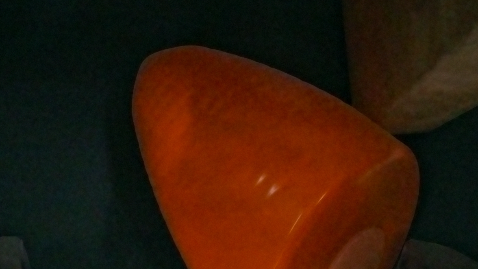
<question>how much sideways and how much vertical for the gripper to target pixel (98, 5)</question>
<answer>Left by 2.2 cm, up by 3.5 cm.</answer>
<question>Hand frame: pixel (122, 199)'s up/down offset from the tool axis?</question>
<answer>Up by 0.6 cm.</answer>
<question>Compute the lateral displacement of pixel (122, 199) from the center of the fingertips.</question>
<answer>Left by 1.6 cm.</answer>
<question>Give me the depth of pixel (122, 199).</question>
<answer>9.3 cm.</answer>
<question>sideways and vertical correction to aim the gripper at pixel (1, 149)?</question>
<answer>Left by 3.7 cm, up by 1.3 cm.</answer>
